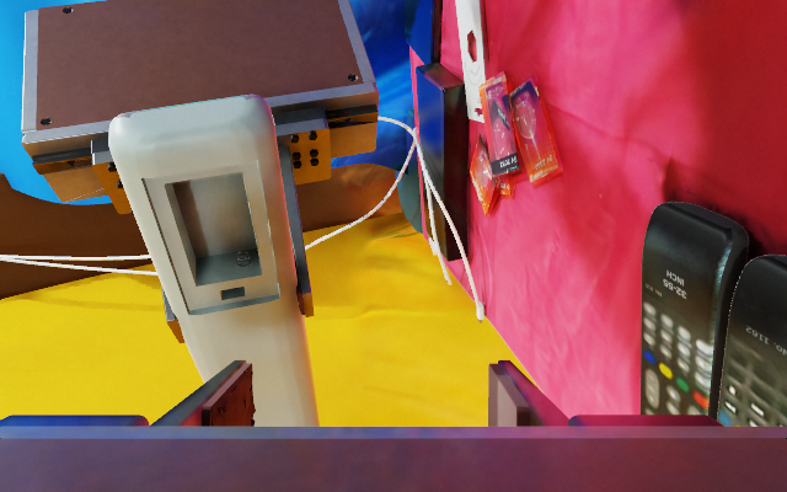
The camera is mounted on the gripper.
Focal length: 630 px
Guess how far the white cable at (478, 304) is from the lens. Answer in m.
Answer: Roughly 0.566m.
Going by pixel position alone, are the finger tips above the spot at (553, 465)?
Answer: Yes.
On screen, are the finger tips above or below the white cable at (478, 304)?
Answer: Below.
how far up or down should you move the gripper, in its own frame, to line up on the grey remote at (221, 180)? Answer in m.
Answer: 0.065m up.
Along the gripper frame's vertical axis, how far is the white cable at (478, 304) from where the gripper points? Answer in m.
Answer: 0.029m down.
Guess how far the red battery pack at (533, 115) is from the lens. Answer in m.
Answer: Roughly 0.392m.
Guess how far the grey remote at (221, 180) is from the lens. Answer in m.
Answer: Roughly 0.210m.
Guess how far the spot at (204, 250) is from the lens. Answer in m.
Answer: Roughly 0.231m.
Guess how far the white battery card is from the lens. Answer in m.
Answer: Roughly 0.465m.
